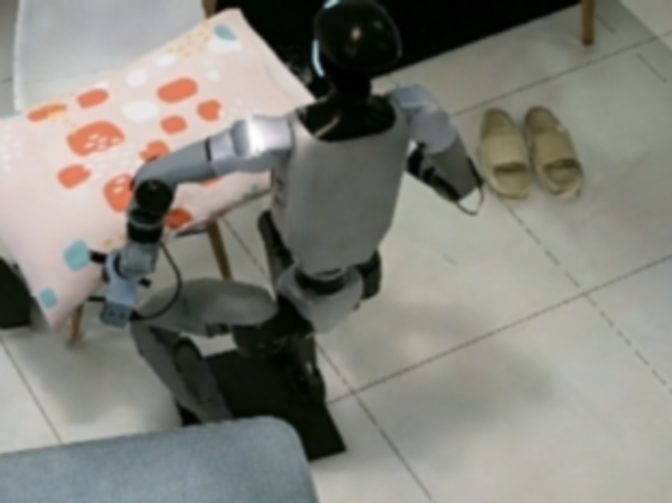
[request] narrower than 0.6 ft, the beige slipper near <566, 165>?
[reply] Yes
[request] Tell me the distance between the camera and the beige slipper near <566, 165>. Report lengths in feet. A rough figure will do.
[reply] 12 ft
